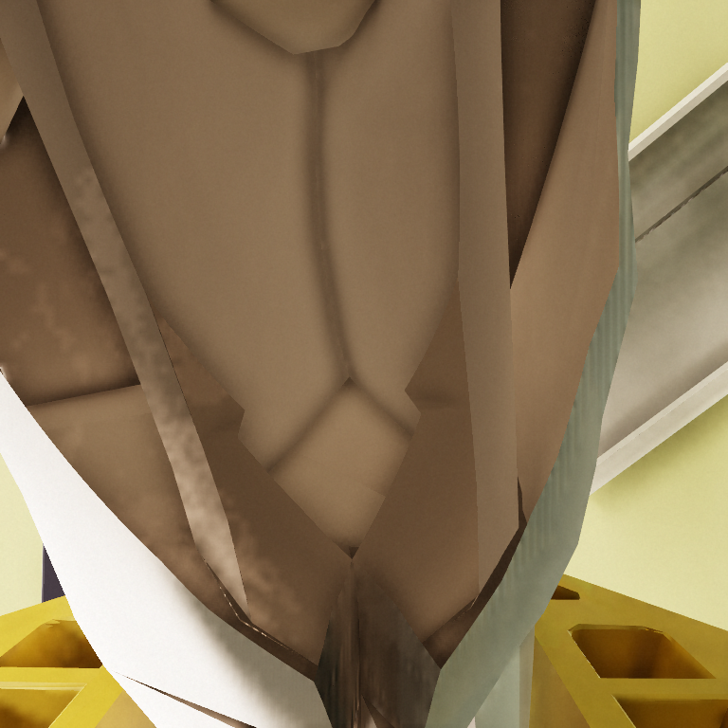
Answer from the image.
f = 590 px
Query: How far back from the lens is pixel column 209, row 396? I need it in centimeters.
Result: 1.8 cm
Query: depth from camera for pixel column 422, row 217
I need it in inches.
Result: 1.0 in
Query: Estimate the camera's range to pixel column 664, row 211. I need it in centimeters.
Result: 23.1 cm
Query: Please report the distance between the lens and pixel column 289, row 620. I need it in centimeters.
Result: 2.1 cm
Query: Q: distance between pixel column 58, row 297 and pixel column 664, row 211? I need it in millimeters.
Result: 242 mm
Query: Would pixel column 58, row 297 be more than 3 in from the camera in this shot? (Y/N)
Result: N
